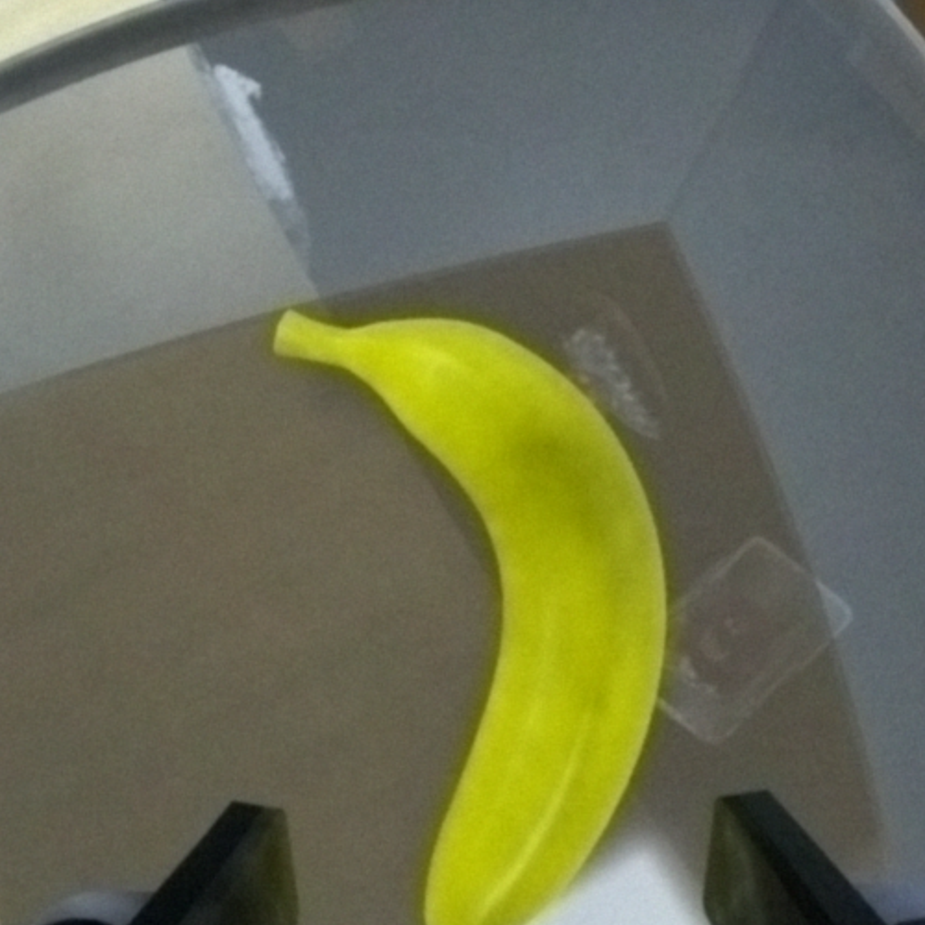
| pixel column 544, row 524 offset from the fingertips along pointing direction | 5 centimeters |
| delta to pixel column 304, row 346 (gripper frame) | left by 5 centimeters, then up by 9 centimeters, then forward by 8 centimeters |
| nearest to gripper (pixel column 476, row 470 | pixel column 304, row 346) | pixel column 476, row 470 |
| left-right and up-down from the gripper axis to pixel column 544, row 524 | right by 1 centimeter / up by 5 centimeters |
